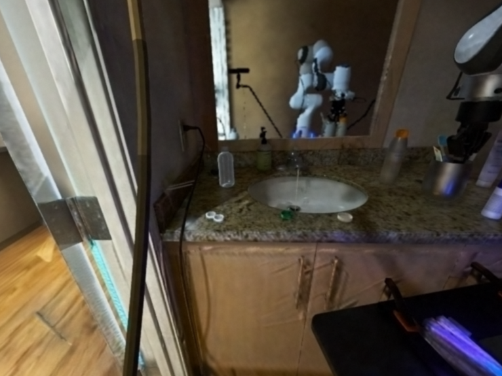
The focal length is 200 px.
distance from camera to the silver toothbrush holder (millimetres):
515
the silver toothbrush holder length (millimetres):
126
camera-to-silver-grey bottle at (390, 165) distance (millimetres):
733
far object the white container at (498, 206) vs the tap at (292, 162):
tap
